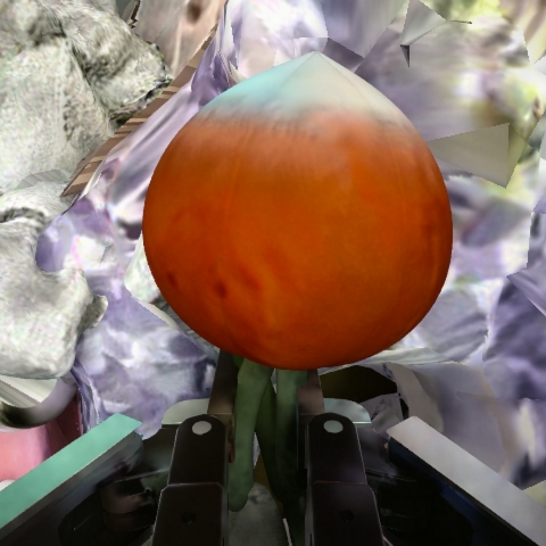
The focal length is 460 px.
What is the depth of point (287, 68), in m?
0.111
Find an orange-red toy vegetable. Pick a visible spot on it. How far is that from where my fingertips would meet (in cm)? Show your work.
Where the fingertips would meet: pixel (264, 373), depth ≈ 15.8 cm
Orange-red toy vegetable: pixel (240, 246), depth ≈ 9.8 cm
Forward = object depth - fingertip depth = 9.8 - 15.8 = -6.0 cm
Right of the fingertips ≈ -0.5 cm
Down from the fingertips ≈ -4.0 cm
Straight-line distance = √(forward² + right² + down²) = √((-6.0)² + (-0.5)² + (-4.0)²) = 7.2 cm
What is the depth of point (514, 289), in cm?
13.7
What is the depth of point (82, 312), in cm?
15.0
